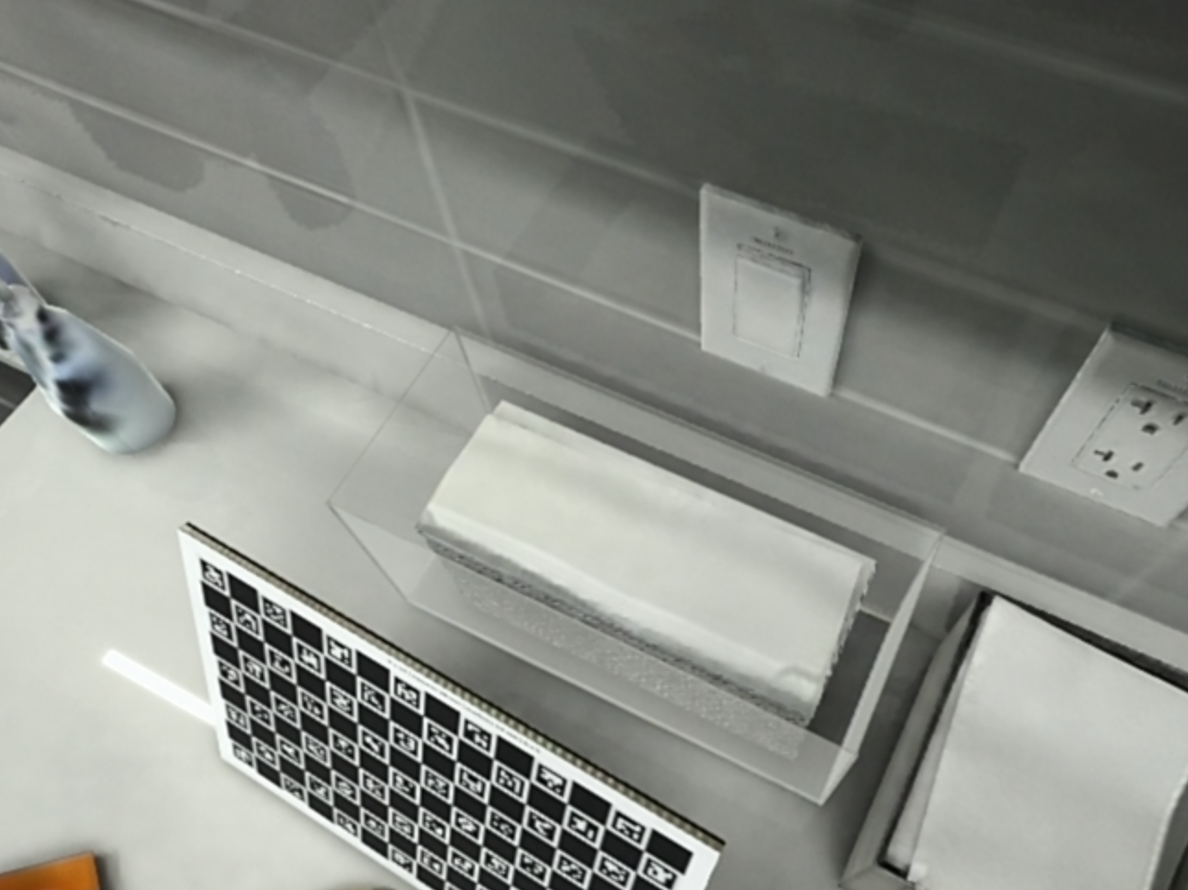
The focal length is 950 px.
**Question:** How wide must the gripper open to fit around the folded paper towels at x=691, y=590? Use a full sentence.
**Answer:** To fit around the folded paper towels at x=691, y=590, the fingers should spread 8.4 centimetres.

**Question:** real length of the folded paper towels at x=691, y=590? Use a full sentence.
**Answer:** The object referred to as the folded paper towels at x=691, y=590 is roughly 23.7 centimetres long.

